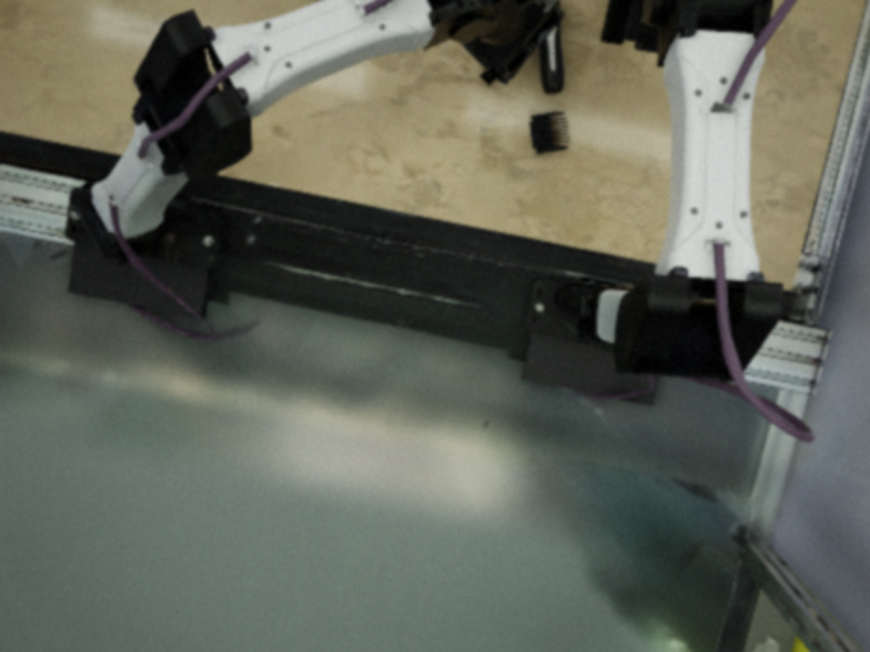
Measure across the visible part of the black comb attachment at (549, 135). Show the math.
Real size ≈ 4.9 cm
Edge pixels: (546, 112), (552, 151)
Size in pixels = √((552 - 546)² + (151 - 112)²) = 39 px
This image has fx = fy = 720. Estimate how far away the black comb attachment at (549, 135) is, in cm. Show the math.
Distance from the camera = focal length × real size / size in pixels = 720 × 4.9 / 39 = 90.5 cm
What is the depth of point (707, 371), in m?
0.551
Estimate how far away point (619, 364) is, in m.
0.570
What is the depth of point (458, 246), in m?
0.968
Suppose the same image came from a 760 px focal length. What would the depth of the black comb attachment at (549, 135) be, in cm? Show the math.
Distance from the camera = focal length × real size / size in pixels = 760 × 4.9 / 39 = 95.5 cm
